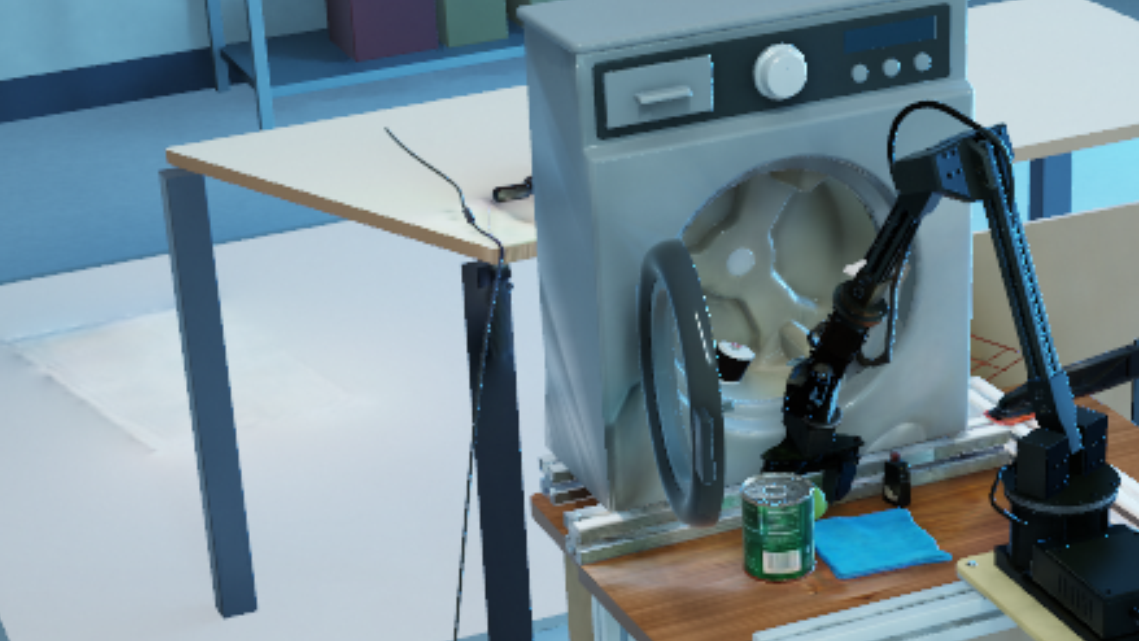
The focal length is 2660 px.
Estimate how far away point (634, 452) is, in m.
2.439
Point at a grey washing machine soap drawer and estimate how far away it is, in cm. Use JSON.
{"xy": [657, 102], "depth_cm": 232.6}
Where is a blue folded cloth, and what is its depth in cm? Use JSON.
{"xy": [847, 538], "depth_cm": 246.1}
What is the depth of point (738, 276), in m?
2.544
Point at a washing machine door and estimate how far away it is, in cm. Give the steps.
Pixel: (683, 330)
Endpoints: (665, 239), (706, 526)
Apparent size = √((706 - 665)² + (526 - 239)²) = 290 px
True size ≈ 24.3 cm
Depth = focal length × true size / apparent size = 2660 × 24.3 / 290 = 222.9 cm
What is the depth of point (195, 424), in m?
3.828
